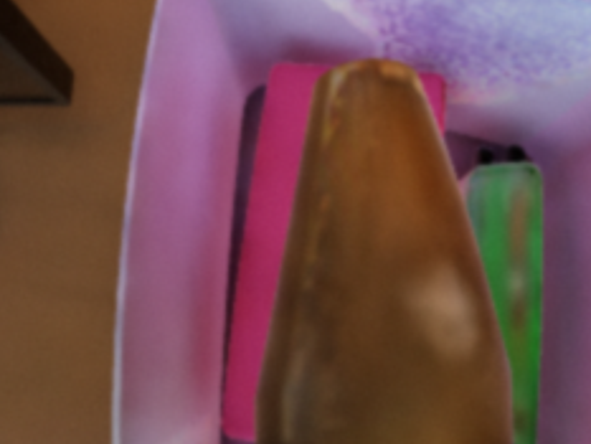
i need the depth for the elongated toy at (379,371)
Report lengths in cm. ~7.3 centimetres
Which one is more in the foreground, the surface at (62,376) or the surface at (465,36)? the surface at (465,36)
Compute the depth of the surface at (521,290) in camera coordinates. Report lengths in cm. ~18.9 centimetres
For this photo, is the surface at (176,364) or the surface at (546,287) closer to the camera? the surface at (176,364)
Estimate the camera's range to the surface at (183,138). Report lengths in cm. ~15.9 centimetres
